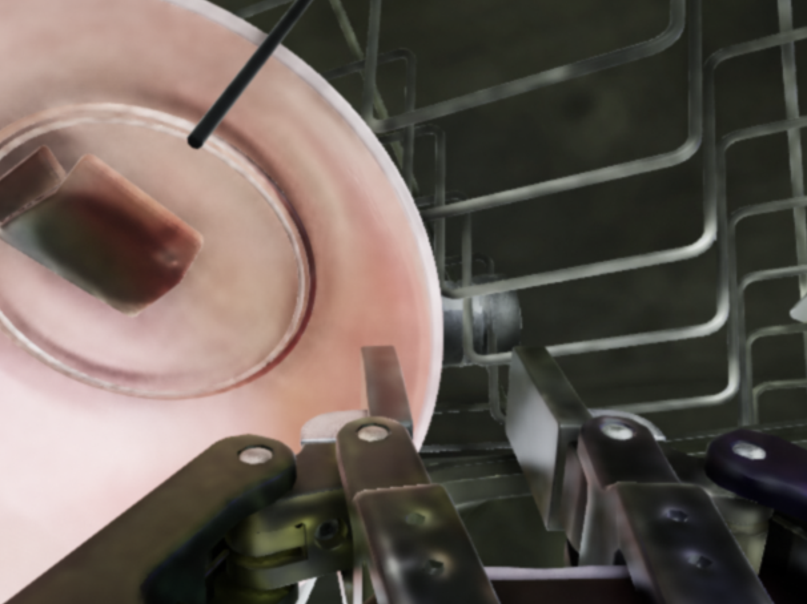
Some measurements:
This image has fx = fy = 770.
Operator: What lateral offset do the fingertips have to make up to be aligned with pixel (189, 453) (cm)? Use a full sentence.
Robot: The side offset from the fingertips to pixel (189, 453) works out to 6 centimetres to the left.
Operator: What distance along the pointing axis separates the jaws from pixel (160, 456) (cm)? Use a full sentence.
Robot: The fingertips would come level with pixel (160, 456) after a forward move of 3 centimetres.
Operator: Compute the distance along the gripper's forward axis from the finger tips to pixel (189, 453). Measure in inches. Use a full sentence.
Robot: Only counting the approach direction, pixel (189, 453) is forward of the fingertip plane by 1 inch.
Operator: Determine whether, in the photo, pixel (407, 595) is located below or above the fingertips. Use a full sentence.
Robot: In the photo, pixel (407, 595) is below the fingertips.
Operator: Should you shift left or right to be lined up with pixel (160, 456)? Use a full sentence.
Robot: Horizontally, pixel (160, 456) is offset from the gripper to the left.
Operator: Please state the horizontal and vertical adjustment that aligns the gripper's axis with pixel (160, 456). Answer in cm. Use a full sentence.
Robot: The in-plane displacement from the gripper axis to pixel (160, 456) amounts to 7 centimetres to the left and 3 centimetres down.
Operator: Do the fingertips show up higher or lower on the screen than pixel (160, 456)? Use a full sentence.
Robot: In the shot, the fingertips appear higher than pixel (160, 456).
